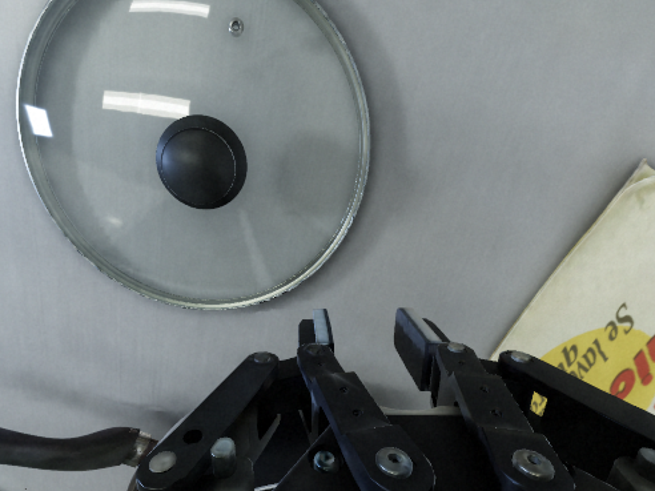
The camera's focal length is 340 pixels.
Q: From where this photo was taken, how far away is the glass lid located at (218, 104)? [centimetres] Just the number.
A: 22.1
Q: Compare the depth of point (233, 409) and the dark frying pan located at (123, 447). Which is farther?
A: dark frying pan located at (123, 447)
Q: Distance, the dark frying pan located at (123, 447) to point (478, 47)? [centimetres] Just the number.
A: 42.7
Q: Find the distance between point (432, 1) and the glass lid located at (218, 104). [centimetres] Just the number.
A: 16.2
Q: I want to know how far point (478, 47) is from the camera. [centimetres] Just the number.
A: 28.0
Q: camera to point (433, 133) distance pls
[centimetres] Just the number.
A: 29.1
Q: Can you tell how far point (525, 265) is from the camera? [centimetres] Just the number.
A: 35.0
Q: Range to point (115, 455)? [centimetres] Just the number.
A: 25.2
